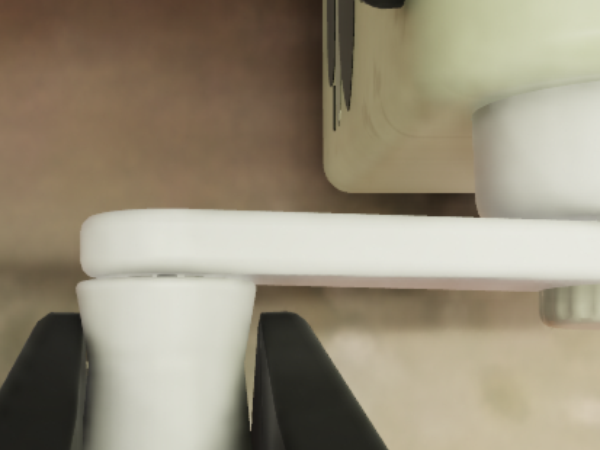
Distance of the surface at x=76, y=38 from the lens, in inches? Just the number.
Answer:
7.9
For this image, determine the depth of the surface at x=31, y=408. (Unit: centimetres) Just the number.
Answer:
11.0
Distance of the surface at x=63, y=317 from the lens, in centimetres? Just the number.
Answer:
12.4
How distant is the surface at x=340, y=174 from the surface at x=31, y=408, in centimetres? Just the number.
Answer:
8.8
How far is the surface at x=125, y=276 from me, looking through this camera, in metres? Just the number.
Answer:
0.122
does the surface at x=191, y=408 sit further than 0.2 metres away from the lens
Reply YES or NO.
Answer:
NO
